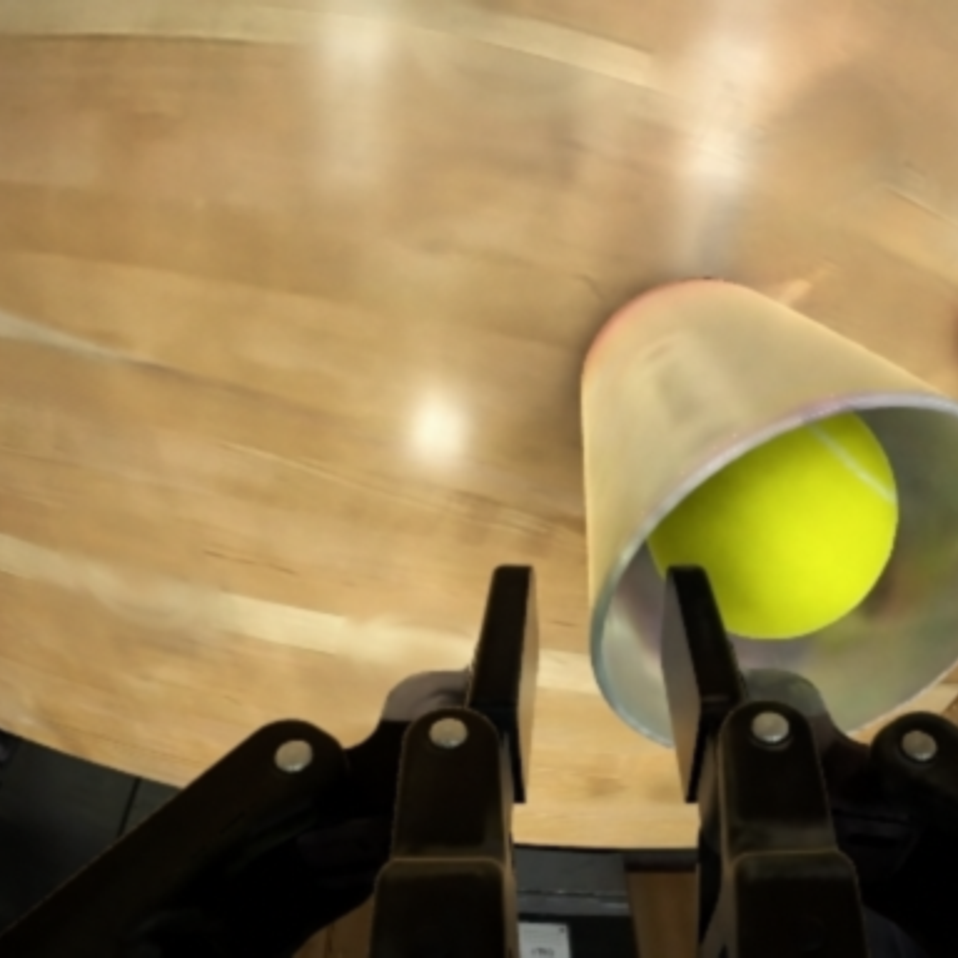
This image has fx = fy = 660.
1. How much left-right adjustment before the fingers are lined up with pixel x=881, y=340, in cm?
11.0 centimetres to the right, roughly.
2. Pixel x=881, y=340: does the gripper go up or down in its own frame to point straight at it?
You'd move up.
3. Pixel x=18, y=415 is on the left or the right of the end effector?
The answer is left.
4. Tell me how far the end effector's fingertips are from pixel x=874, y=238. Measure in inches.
approx 6.6 inches
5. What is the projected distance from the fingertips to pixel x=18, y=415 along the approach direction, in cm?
Around 9.6 centimetres forward.
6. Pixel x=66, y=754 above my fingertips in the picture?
No.
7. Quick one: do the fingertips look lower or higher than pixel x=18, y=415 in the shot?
The fingertips are lower in the shot.
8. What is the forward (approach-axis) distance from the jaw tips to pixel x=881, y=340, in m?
About 0.128 metres, forward only.
